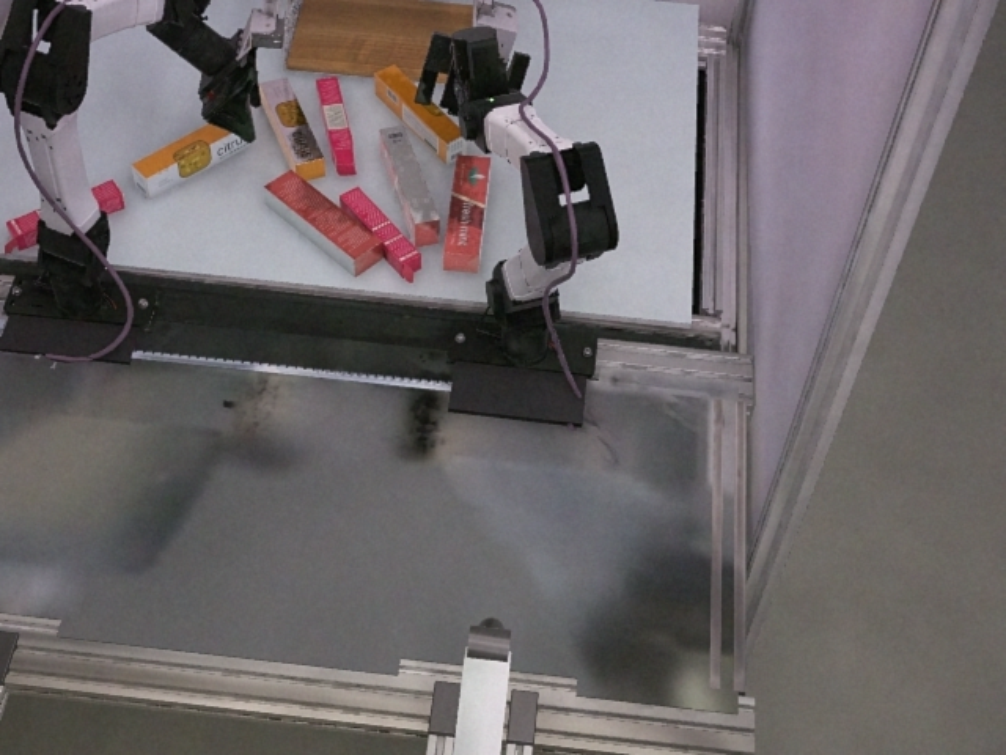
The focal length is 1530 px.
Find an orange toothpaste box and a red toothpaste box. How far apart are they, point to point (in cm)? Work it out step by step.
Orange toothpaste box: at (209, 139), depth ~ 226.5 cm
Red toothpaste box: at (312, 209), depth ~ 219.4 cm
Offset across the image ~ 19.6 cm
Depth offset = 226.5 - 219.4 = 7.1 cm
Total distance = sqrt(offset across the image**2 + depth offset**2) = sqrt(19.6**2 + 7.1**2) = 20.8 cm
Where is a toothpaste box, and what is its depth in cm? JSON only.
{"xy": [412, 202], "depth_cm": 219.4}
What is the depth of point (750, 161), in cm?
237.5
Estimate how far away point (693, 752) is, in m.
1.760
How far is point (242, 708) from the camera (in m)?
1.753
